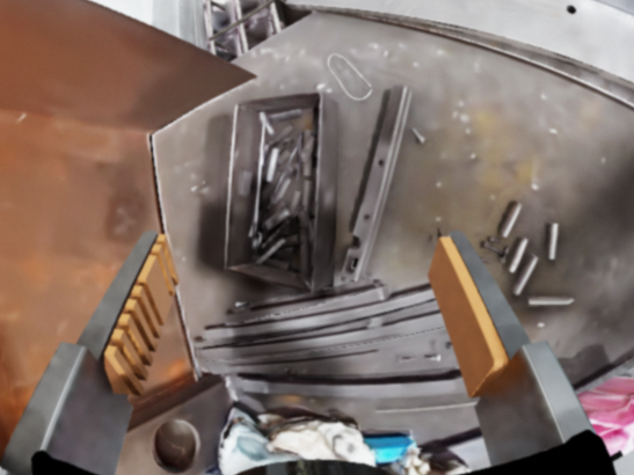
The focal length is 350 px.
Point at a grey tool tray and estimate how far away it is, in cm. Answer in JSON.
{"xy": [326, 161], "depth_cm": 31.6}
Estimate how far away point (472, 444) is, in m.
0.249
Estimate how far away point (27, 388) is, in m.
0.224
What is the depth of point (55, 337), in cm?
26.9
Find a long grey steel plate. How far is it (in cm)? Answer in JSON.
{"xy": [511, 9], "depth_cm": 24.3}
